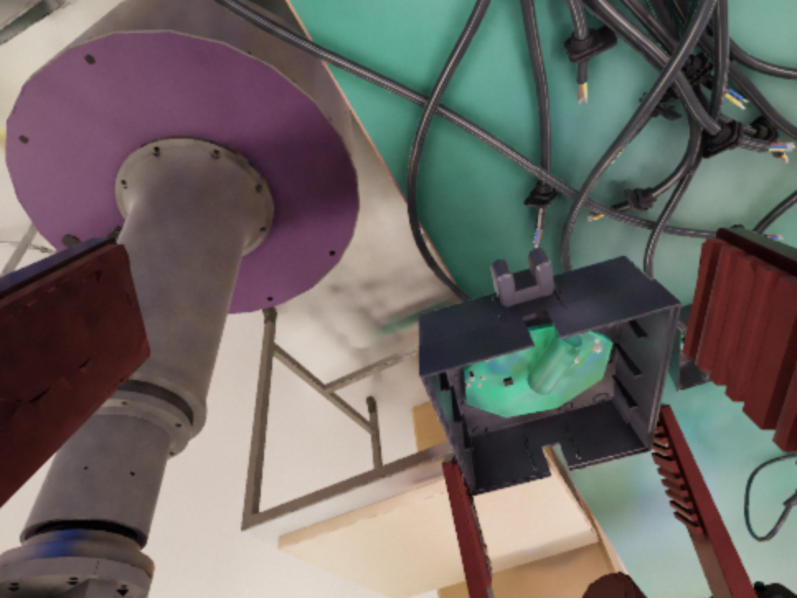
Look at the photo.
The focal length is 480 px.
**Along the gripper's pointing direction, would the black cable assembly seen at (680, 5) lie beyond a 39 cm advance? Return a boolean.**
False

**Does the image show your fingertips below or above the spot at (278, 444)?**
Above

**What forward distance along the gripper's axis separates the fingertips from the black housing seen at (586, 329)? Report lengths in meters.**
0.043

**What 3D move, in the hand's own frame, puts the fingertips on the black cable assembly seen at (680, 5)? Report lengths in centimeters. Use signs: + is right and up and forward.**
[12.7, 6.9, 18.9]

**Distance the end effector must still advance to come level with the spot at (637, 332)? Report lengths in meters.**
0.062

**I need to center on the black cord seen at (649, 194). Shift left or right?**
right

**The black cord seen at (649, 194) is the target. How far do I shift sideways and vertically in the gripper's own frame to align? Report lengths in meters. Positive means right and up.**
[0.140, -0.026]

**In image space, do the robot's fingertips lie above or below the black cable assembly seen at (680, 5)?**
Below

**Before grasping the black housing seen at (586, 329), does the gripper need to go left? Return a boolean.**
False

